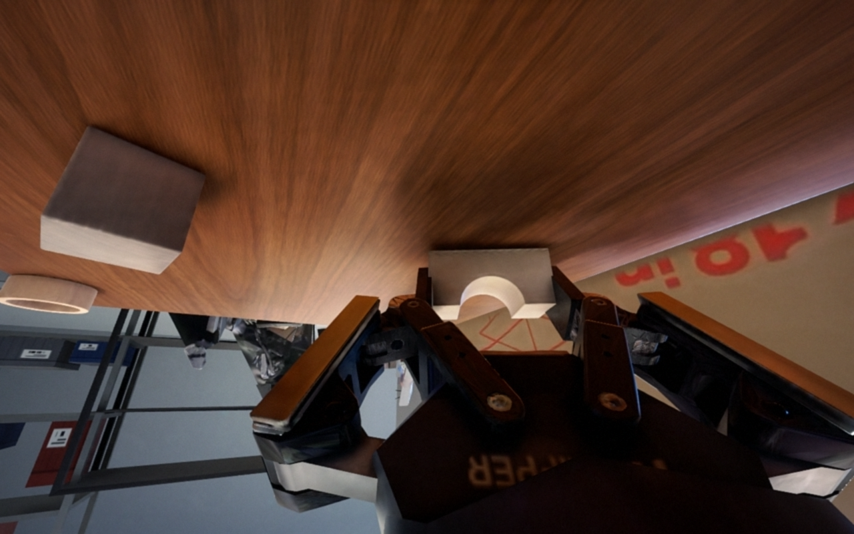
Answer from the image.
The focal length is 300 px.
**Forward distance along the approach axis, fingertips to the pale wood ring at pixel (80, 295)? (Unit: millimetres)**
24 millimetres.

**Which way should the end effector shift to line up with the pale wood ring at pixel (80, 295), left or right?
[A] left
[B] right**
[A]

